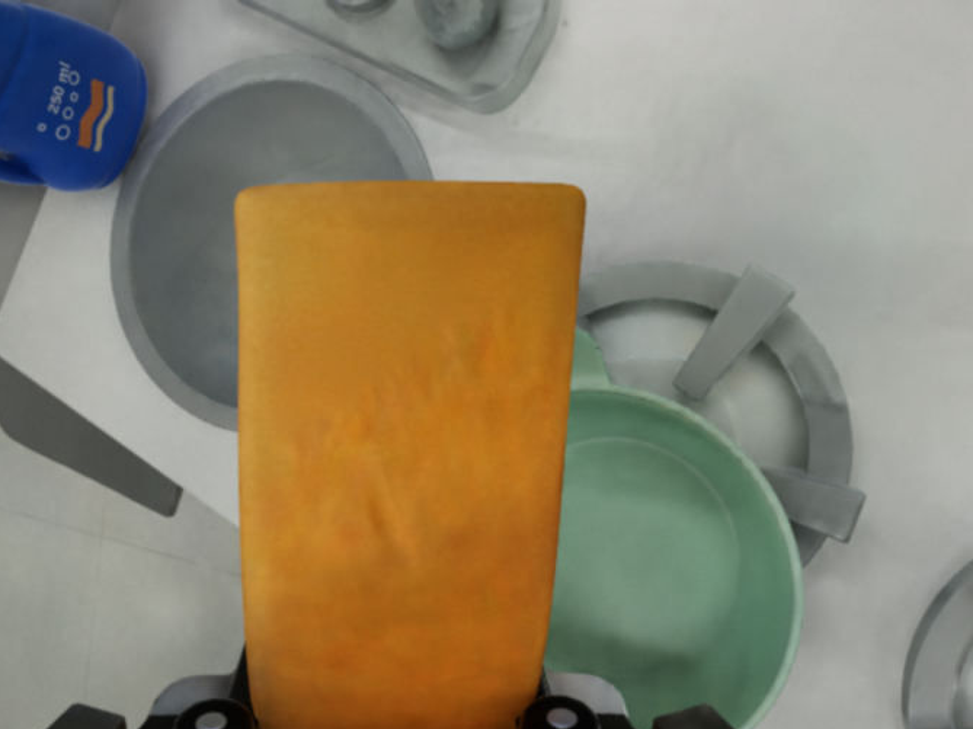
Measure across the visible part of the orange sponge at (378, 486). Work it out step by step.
True size ≈ 5.0 cm
Opposite edges: (238, 486), (562, 486)
Size in pixels = 562 - 238 = 324 px
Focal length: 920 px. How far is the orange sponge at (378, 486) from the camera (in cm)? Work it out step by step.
Distance from the camera = focal length × true size / size in pixels = 920 × 5.0 / 324 = 14.2 cm
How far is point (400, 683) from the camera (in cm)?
14.2
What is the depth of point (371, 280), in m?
0.15
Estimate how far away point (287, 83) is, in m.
0.40
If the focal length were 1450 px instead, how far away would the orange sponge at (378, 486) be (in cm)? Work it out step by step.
Distance from the camera = focal length × true size / size in pixels = 1450 × 5.0 / 324 = 22.4 cm
